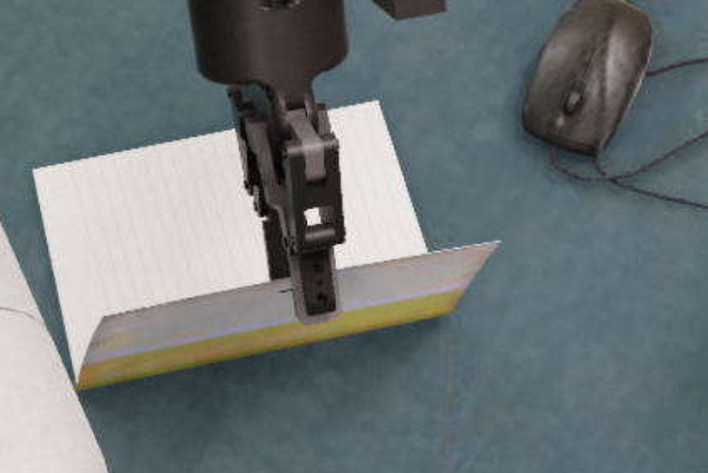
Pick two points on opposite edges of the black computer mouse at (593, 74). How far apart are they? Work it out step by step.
Real span: about 6.0 cm
Edges: (539, 52), (636, 93)
Apparent span = sqrt((636 - 539)^2 + (93 - 52)^2) = 105 px
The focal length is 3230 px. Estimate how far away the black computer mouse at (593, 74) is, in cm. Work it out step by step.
Depth = focal length * real span / apparent span = 3230 * 6.0 / 105 = 184.6 cm
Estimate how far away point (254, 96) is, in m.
1.577
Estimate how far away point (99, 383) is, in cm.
172.1
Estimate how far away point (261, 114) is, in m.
1.564
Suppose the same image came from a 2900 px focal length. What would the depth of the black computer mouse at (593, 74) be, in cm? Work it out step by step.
Depth = focal length * real span / apparent span = 2900 * 6.0 / 105 = 165.7 cm
